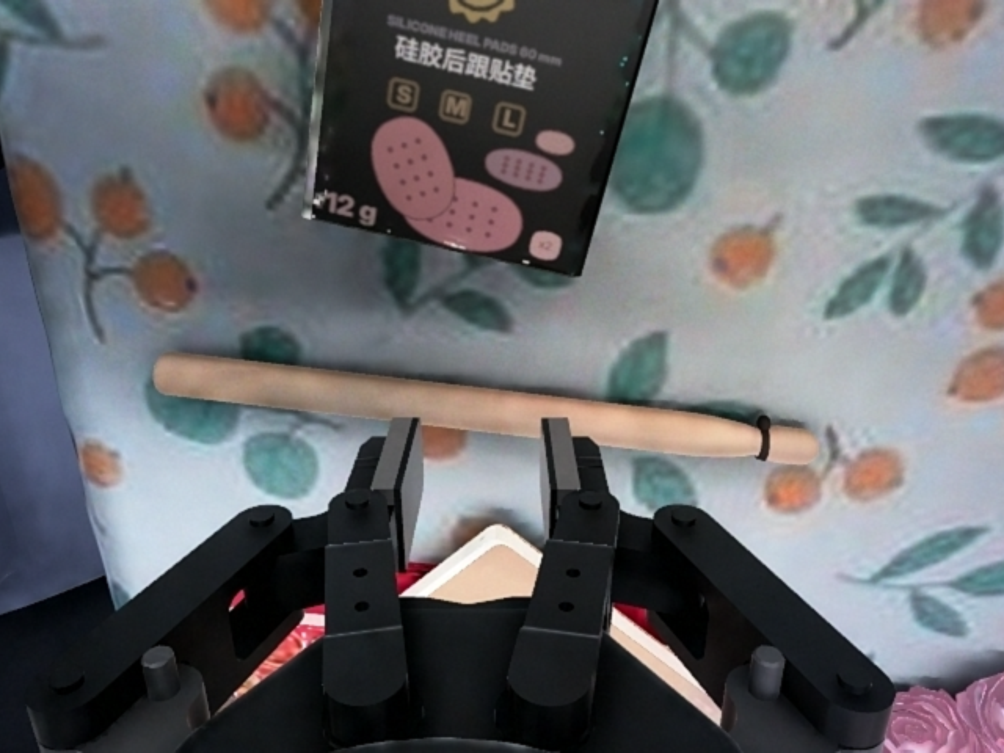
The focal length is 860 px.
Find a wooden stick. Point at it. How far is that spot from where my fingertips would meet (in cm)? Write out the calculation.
Where the fingertips would meet: at (480, 462), depth: about 21.7 cm
Wooden stick: at (447, 414), depth: about 29.9 cm
Ahead = object depth - fingertip depth = 29.9 - 21.7 = 8.2 cm
Right of the fingertips: about -1.4 cm
Down from the fingertips: about -0.8 cm
Total distance = sqrt(ahead^2 + right^2 + down^2) = sqrt(8.2^2 + (-1.4)^2 + (-0.8)^2) = 8.4 cm
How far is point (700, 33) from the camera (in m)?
0.246
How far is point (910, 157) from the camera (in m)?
0.261
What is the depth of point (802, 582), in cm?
35.0
